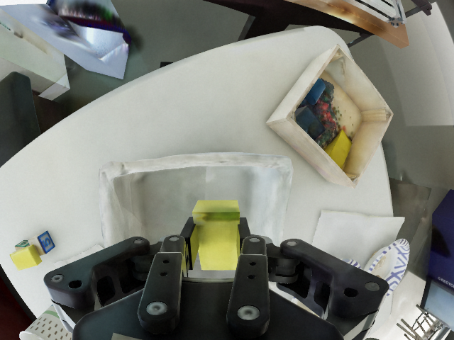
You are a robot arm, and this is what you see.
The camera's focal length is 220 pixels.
I'm trying to aim at the letter cube located at (42, 241) — tell me the sideways and up/down shift. Give it in centimeters.
Left 26.2cm / down 6.8cm.
What translation, sideways and vertical only, points the jaws at the wooden box located at (362, 115) in centimeters?
Right 22.4cm / up 11.5cm.
how far till the fingertips are even with the wooden box located at (362, 115)
Give it in centimeters.
Approx. 15.5cm.
How much more forward travel do the fingers need to be level with the letter cube located at (42, 241) in centimeters?
Approx. 6.4cm.
